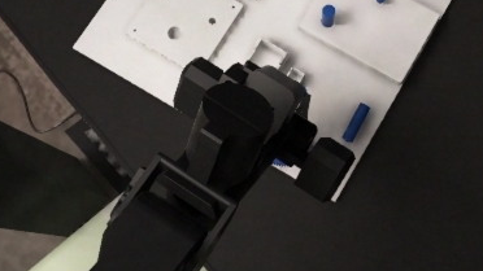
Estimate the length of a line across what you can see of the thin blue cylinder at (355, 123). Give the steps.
True span ≈ 5.2 cm
Opposite edges: (346, 141), (366, 104)
Apparent span = √((366 - 346)² + (141 - 104)²) = 42 px
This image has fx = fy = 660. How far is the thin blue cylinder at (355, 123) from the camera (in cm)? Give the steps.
Depth = focal length · true span / apparent span = 660 · 5.2 / 42 = 81.7 cm
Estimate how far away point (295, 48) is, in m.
0.841
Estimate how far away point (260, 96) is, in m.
0.528
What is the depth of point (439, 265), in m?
0.783
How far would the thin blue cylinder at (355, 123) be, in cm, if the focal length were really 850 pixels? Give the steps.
Depth = focal length · true span / apparent span = 850 · 5.2 / 42 = 105.2 cm
